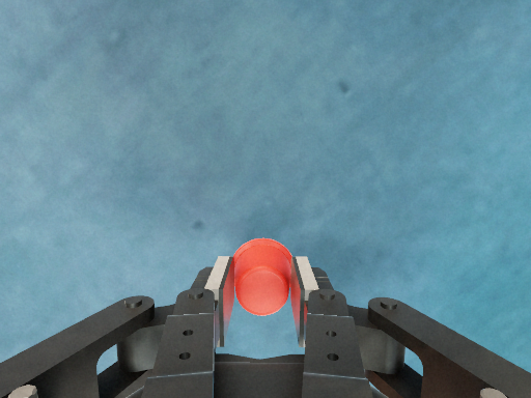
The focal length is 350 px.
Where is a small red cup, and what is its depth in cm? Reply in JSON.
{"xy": [266, 291], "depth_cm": 14.6}
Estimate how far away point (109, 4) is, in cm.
19.5
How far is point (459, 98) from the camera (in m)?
0.20
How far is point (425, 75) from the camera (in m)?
0.20
